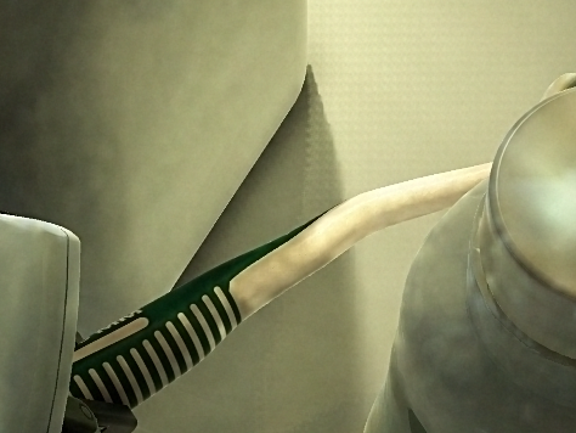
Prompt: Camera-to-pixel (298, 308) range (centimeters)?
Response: approximately 71.5 cm

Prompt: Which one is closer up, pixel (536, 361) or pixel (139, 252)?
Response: pixel (536, 361)

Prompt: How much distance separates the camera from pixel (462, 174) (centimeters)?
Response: approximately 64.0 cm

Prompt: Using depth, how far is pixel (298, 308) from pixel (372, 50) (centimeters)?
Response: approximately 10.6 cm

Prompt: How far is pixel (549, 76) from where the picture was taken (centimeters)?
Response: approximately 75.8 cm

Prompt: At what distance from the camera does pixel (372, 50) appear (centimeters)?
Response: approximately 76.5 cm

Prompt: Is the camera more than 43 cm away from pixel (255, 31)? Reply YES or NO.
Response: YES

